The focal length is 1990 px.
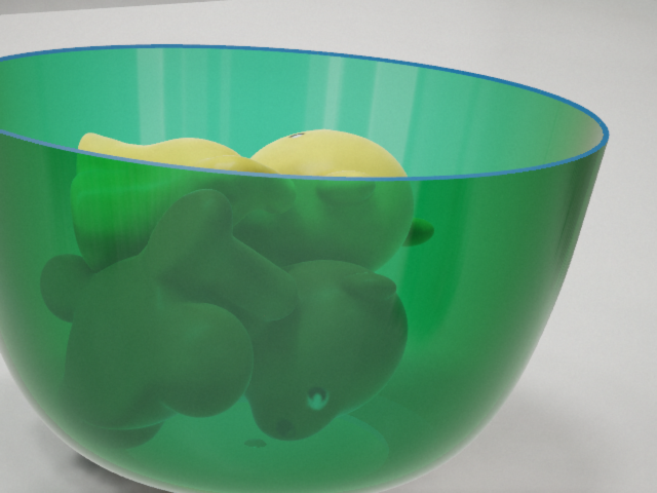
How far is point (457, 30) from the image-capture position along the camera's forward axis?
116.2cm

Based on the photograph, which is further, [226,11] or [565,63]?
[226,11]

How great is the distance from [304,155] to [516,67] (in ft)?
1.92

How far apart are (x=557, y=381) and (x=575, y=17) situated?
73.3 cm

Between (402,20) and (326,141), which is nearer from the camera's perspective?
(326,141)

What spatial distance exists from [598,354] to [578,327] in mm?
26

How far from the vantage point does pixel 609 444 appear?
1.629ft

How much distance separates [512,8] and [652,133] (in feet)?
1.27

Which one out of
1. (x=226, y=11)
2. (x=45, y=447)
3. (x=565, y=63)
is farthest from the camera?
(x=226, y=11)

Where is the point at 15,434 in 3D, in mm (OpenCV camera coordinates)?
(-75, 45, 475)

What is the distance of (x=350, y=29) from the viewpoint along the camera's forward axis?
113.8 centimetres

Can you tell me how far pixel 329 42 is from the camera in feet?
3.56

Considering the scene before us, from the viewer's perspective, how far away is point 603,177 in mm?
799

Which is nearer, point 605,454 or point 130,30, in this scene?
point 605,454

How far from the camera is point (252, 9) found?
1.19 meters

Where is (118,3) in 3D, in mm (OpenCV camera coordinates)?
(-123, -142, 1163)

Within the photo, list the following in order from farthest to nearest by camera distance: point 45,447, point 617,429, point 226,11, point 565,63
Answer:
point 226,11 > point 565,63 > point 617,429 > point 45,447

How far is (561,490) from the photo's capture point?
46.4 centimetres

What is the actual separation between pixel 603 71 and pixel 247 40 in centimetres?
19.1

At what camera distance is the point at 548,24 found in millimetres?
1212

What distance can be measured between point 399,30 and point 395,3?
0.11m

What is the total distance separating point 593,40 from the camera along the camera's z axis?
1159mm

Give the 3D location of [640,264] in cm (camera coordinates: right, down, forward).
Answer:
(10.5, 0.6, 66.9)
